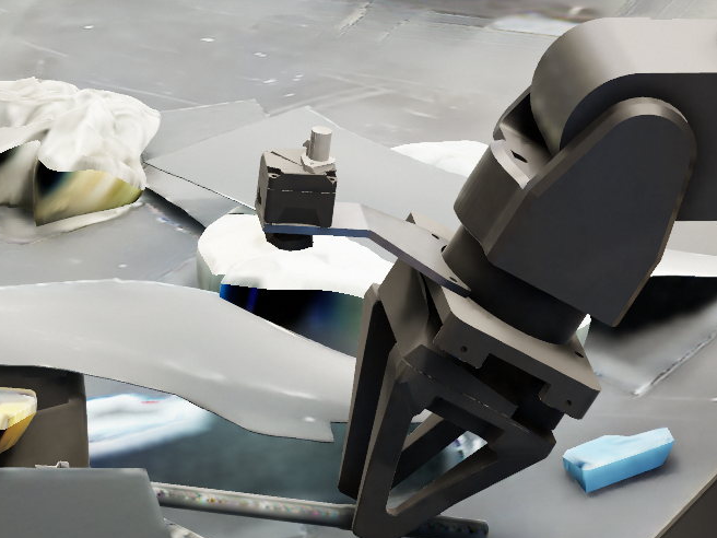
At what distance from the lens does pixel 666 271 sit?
6.147 feet

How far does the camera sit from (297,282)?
181.3cm

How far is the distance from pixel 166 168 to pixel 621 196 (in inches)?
13.26

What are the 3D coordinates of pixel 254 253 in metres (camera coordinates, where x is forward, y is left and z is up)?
(1.841, 0.043, 0.006)

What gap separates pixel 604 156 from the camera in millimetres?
1599

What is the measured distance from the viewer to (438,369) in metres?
1.621

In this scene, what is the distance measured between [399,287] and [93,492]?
136mm

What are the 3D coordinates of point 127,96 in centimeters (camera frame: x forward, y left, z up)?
(204.1, 10.4, 7.8)

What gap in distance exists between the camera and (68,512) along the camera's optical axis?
5.331ft

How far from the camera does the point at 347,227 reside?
162.4cm

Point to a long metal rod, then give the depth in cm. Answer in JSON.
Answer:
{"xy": [343, 519], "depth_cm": 167.6}

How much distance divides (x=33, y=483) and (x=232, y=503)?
7.8cm

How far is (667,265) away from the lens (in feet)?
6.237

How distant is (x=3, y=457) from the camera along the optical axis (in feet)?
5.538

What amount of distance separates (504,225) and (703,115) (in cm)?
8.1

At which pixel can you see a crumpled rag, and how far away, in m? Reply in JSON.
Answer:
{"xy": [97, 139], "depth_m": 1.985}
